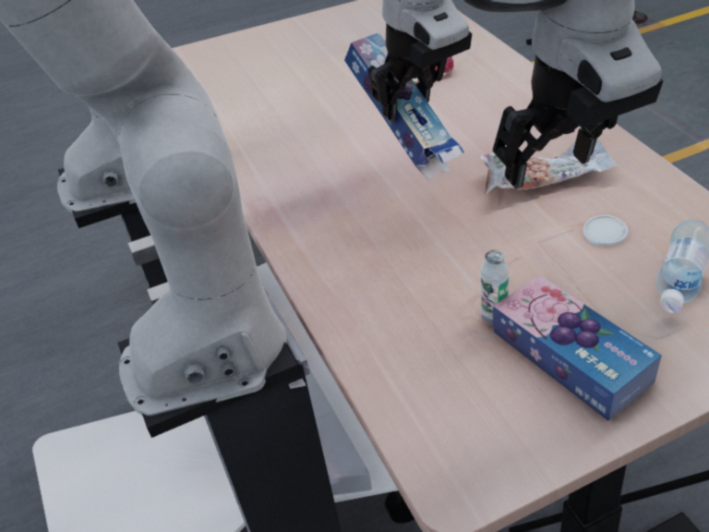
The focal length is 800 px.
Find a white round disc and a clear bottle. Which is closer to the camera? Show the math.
White round disc: at (592, 229), depth ≈ 126.7 cm
Clear bottle: at (699, 240), depth ≈ 114.5 cm
Depths: 114.5 < 126.7
Answer: clear bottle
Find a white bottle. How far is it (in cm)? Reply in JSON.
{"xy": [491, 273], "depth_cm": 105.9}
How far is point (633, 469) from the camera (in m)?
1.747
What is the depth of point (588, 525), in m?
1.302
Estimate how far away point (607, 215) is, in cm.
128.7
